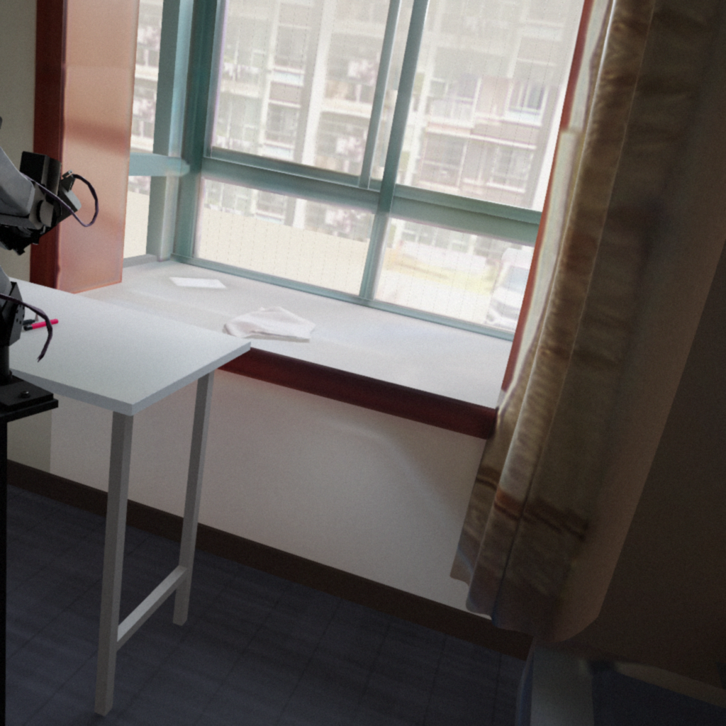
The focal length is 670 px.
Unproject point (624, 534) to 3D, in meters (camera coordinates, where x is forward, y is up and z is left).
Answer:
(1.579, -0.405, -0.618)

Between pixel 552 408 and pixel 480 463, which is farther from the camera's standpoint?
pixel 480 463

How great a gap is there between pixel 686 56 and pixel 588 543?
3.230ft

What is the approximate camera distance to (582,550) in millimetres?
1471

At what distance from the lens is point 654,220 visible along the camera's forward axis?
4.153ft

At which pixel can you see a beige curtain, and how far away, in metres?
(529, 506), 1.478 metres

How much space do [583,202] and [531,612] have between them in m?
0.927

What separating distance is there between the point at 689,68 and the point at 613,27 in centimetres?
15.5

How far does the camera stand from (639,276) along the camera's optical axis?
1.300 meters

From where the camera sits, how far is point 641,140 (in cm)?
122.7

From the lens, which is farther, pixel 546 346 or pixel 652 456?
pixel 652 456

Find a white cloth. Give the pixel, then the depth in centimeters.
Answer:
(262, 322), 194.7 centimeters

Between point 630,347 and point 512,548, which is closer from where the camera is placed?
point 630,347

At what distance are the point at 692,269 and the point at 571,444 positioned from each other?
16.74 inches

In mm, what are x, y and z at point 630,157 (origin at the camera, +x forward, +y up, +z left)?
(1239, 382, -497)

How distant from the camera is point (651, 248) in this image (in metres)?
1.279

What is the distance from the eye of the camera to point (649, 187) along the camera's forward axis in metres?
1.252

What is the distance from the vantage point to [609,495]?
4.713 ft

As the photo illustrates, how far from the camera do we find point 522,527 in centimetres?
149.5
